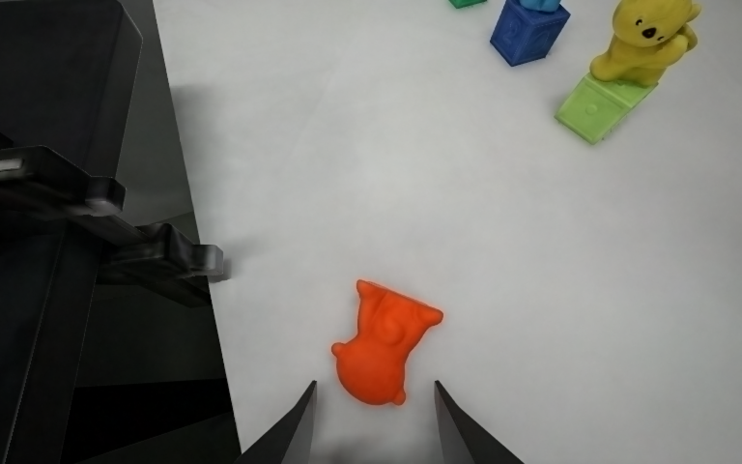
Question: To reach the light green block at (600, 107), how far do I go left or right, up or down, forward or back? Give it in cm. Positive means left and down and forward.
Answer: (-22.9, -22.1, 12.2)

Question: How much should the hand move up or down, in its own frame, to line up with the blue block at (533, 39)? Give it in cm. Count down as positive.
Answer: -31.9

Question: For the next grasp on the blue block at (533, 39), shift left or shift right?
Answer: right

